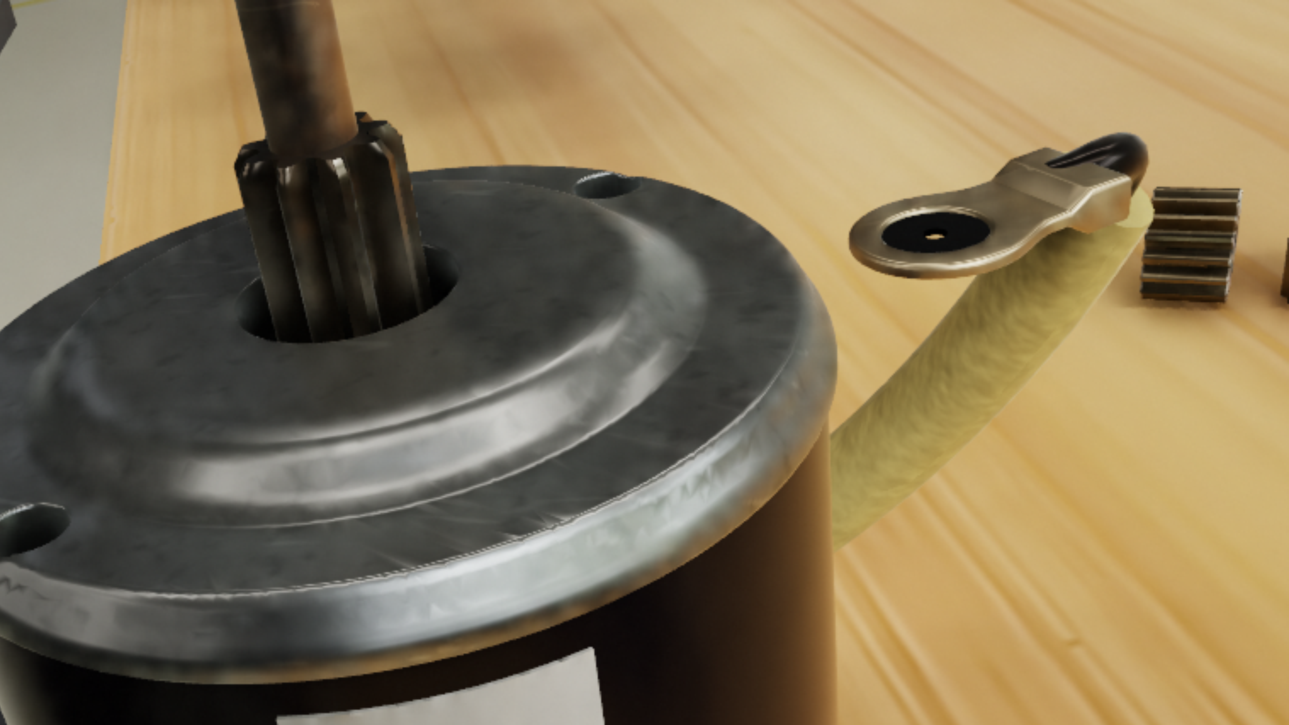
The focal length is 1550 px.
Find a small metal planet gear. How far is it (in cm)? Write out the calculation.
Pixel: (1186, 274)
Edges: (1185, 302), (1195, 187)
Apparent span = sqrt((1195 - 1185)**2 + (302 - 187)**2) = 115 px
True span ~ 1.9 cm
Distance = focal length * true span / apparent span = 1550 * 1.9 / 115 = 25.6 cm
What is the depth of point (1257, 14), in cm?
36.3
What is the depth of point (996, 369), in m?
0.15
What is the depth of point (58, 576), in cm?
9.5
